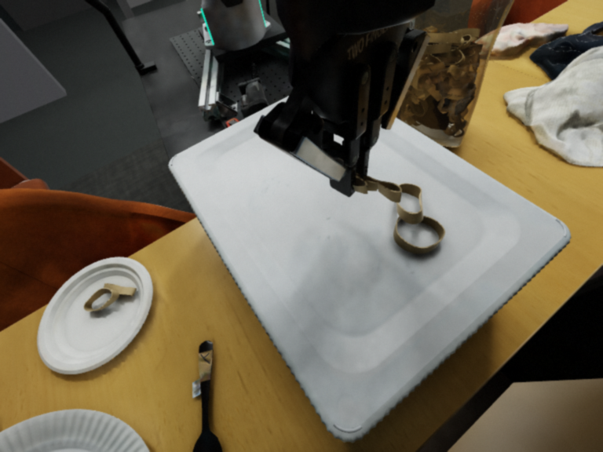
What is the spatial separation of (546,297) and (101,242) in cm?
86.7

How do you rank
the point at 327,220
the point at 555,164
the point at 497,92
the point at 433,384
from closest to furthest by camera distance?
the point at 327,220, the point at 433,384, the point at 555,164, the point at 497,92

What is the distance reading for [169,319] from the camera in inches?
15.52

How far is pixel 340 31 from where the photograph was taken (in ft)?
0.344

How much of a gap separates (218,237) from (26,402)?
0.375m

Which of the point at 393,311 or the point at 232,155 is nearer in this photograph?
the point at 393,311

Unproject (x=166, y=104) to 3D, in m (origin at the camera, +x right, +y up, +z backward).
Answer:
(-0.357, 0.320, -0.698)

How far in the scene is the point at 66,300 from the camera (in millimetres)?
421

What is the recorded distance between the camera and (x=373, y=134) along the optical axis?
0.607ft

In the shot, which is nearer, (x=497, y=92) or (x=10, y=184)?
(x=497, y=92)

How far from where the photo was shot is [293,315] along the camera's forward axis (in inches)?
8.70

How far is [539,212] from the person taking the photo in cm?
24.3

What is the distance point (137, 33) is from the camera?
0.977m

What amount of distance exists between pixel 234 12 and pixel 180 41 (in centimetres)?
36.2

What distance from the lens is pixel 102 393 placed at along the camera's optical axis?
0.352m

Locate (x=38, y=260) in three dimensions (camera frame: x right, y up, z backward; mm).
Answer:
(-582, -77, -587)

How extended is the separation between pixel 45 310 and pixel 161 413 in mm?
257
